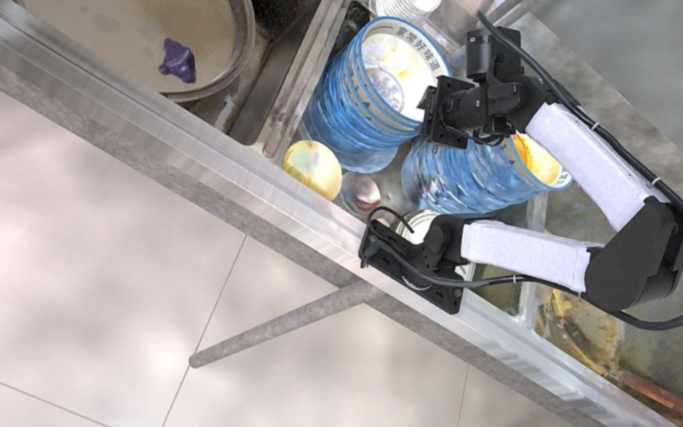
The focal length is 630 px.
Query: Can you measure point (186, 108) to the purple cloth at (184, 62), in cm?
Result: 11.2
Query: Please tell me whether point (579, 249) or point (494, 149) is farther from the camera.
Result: point (494, 149)
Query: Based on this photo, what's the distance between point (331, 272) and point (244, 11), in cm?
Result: 48.0
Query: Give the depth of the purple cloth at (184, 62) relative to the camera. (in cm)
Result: 100.9
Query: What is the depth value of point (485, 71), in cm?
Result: 82.4
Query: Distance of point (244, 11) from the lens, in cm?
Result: 110.0
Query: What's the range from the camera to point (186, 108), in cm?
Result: 110.3
